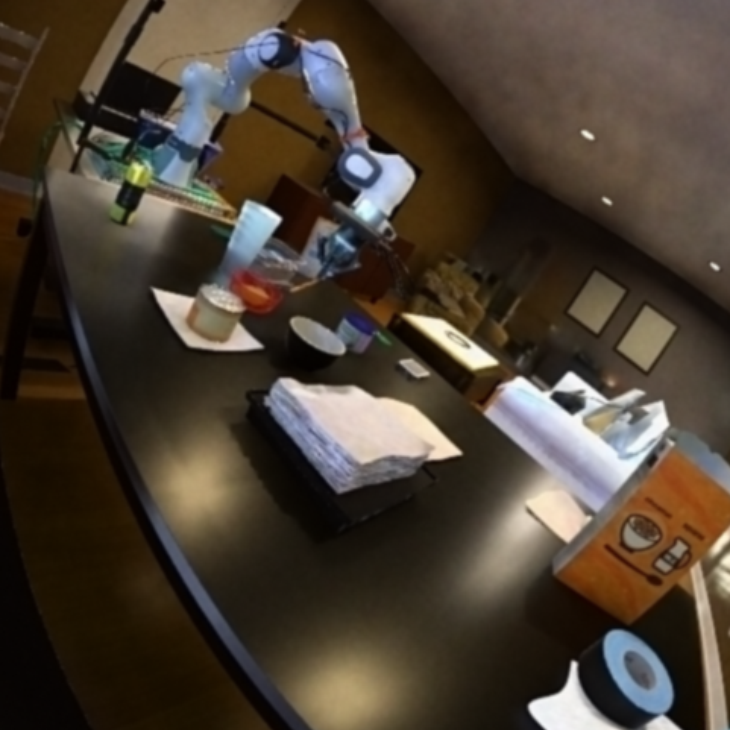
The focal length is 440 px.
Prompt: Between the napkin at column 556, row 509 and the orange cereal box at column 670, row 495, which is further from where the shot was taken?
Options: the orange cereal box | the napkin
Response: the napkin

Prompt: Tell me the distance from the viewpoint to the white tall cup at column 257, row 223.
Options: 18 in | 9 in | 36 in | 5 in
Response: 36 in

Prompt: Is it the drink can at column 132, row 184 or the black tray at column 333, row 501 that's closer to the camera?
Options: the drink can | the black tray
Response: the black tray

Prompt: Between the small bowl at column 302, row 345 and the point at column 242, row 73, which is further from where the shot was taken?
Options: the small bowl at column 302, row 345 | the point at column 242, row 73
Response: the point at column 242, row 73

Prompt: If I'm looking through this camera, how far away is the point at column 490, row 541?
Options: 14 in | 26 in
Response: 26 in

